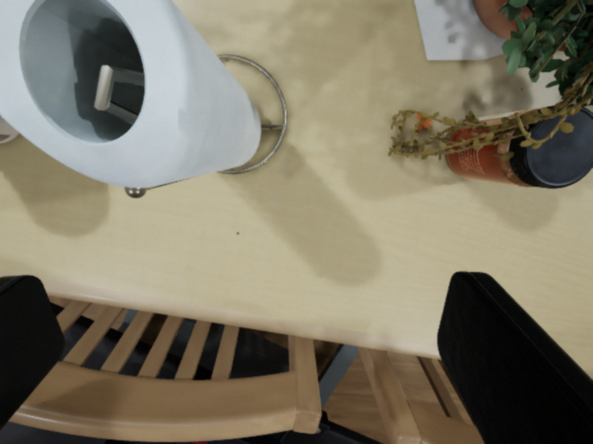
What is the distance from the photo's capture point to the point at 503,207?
1.395 ft

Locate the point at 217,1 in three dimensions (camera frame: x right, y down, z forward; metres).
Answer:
(-0.087, -0.242, 0.349)

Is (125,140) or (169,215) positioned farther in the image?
(169,215)

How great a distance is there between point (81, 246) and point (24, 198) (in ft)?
0.272

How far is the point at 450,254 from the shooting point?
435 mm

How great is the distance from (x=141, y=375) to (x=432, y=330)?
396 millimetres

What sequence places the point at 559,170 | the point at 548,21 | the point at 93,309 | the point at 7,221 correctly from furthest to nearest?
the point at 93,309
the point at 7,221
the point at 559,170
the point at 548,21

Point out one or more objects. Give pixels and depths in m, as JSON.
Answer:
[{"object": "paper towel holder", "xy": [102, 92], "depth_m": 0.109}, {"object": "potted green plant", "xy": [526, 41], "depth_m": 0.168}]

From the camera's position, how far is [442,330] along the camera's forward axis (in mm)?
69

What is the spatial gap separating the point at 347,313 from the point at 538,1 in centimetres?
37.4

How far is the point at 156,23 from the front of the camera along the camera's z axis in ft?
0.316

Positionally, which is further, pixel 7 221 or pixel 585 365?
pixel 585 365

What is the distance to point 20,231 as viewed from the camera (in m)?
0.387

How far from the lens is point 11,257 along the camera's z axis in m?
0.393

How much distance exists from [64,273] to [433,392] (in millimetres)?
1472

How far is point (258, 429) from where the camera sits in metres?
0.349

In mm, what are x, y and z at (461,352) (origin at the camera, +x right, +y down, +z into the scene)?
(32, 25, 61)

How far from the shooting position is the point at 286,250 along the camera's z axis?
417mm
